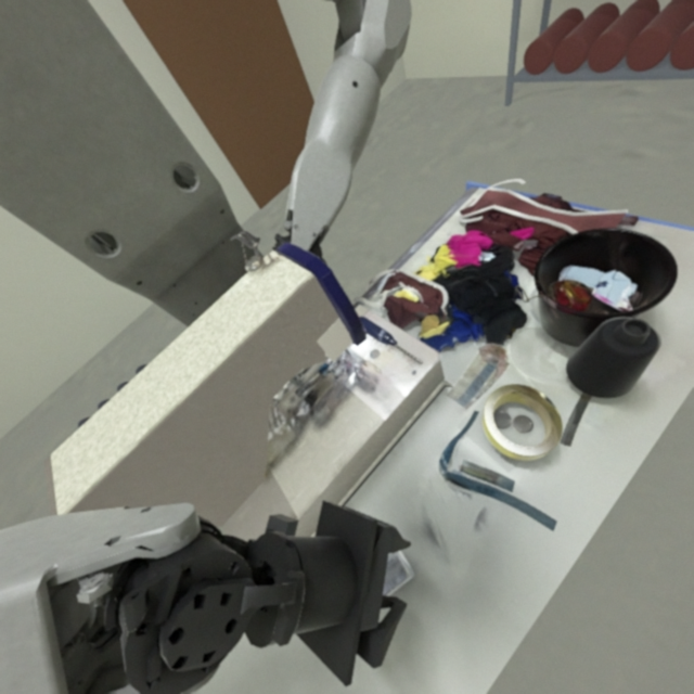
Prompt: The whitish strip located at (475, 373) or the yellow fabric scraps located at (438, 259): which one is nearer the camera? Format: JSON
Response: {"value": "whitish strip"}

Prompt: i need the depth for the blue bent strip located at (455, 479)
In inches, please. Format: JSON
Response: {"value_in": 17.3}

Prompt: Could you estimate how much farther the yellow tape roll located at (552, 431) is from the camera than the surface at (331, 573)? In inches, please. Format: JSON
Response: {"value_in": 7.0}

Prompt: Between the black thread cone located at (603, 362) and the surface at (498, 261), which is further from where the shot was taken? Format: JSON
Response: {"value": "surface at (498, 261)"}

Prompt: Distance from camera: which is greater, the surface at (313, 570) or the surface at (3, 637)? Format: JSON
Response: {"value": "surface at (313, 570)"}

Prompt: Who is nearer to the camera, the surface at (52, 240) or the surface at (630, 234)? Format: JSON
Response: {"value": "surface at (52, 240)"}

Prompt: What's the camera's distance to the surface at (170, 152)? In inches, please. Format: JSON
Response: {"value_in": 13.2}

